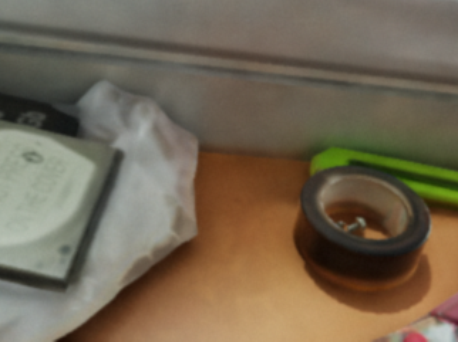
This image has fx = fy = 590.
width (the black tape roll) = 5.6 cm
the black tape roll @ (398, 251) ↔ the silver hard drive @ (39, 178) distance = 15.0 cm
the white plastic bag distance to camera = 27.3 cm
